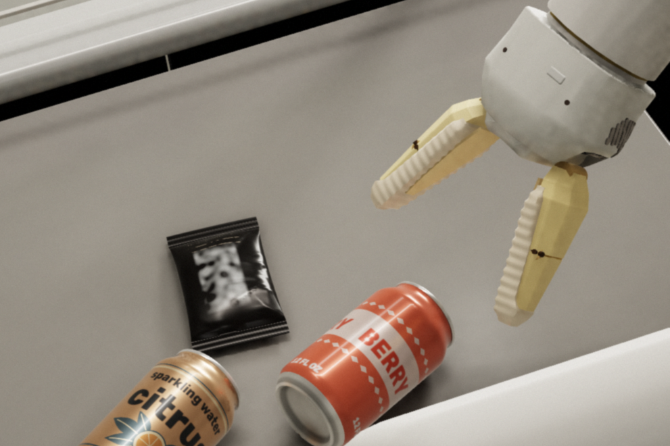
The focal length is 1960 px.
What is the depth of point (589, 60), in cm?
113.9
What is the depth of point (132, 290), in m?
1.42
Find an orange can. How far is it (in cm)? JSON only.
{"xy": [196, 398], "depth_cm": 125.8}
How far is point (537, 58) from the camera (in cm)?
115.6
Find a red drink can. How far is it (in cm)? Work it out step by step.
Location: (327, 403)
Endpoints: (290, 425), (440, 303)
Size in pixels = √((440 - 290)² + (425 - 303)²) = 193 px
Physical size ≈ 12.7 cm
Depth = focal length × physical size / size in pixels = 1960 × 12.7 / 193 = 129.0 cm
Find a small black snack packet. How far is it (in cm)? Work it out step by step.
Location: (220, 315)
Endpoints: (183, 295), (270, 274)
Size in pixels = √((270 - 183)² + (295 - 274)²) = 89 px
Physical size ≈ 6.4 cm
Depth = focal length × physical size / size in pixels = 1960 × 6.4 / 89 = 140.9 cm
